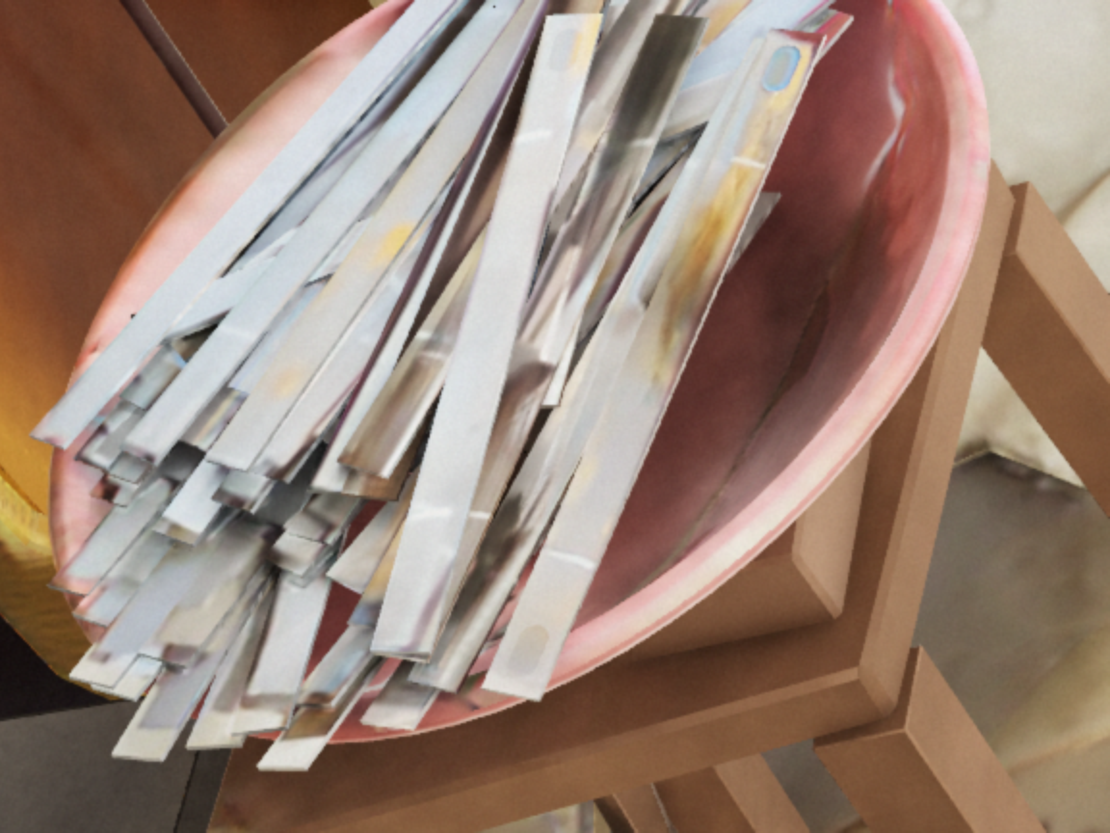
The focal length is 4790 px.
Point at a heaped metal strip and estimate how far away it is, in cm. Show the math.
Pixel: (251, 311)
Opposite edges: (119, 445), (514, 16)
Size in pixels = √((514 − 119)² + (445 − 16)²) = 583 px
True size ≈ 21.9 cm
Depth = focal length × true size / size in pixels = 4790 × 21.9 / 583 = 179.9 cm
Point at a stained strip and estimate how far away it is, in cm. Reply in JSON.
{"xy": [744, 172], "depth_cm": 166.2}
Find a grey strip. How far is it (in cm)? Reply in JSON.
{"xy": [455, 465], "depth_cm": 163.4}
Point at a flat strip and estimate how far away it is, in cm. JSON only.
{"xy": [636, 139], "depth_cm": 169.3}
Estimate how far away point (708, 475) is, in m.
1.68
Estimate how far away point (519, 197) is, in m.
1.70
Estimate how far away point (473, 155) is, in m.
1.73
